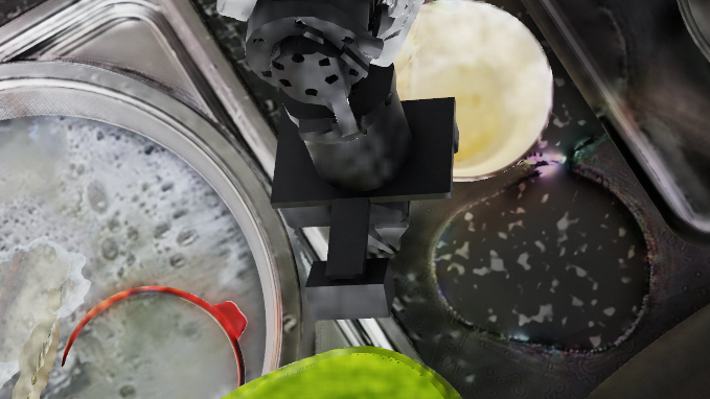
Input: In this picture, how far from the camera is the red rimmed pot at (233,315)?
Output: around 40.3 inches
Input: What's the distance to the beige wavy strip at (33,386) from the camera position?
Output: around 39.6 inches
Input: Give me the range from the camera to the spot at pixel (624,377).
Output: around 37.0 inches
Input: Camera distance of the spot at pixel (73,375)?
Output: around 40.0 inches
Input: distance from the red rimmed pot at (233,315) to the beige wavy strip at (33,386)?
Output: around 5.6 inches
